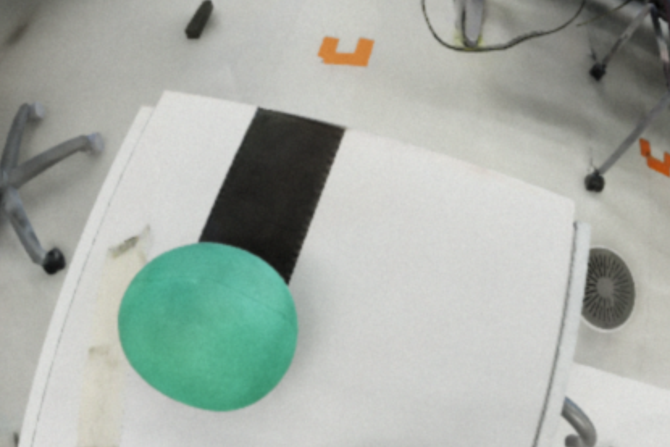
Question: will need to grip the green plush toy at column 233, row 330, how wide is it
Answer: 6.5 cm

